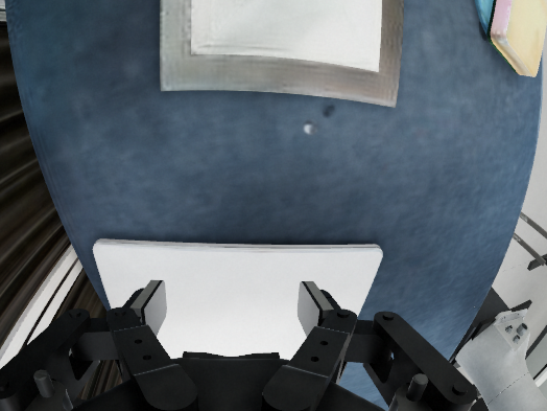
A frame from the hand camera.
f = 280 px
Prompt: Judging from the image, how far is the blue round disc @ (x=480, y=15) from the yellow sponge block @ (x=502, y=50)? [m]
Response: roughly 0.040 m

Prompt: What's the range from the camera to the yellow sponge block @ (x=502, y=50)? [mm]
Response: About 184 mm.

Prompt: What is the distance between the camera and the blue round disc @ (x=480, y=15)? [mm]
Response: About 181 mm.

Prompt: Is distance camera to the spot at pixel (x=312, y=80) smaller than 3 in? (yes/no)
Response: no

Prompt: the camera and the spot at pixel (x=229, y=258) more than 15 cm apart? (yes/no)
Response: yes

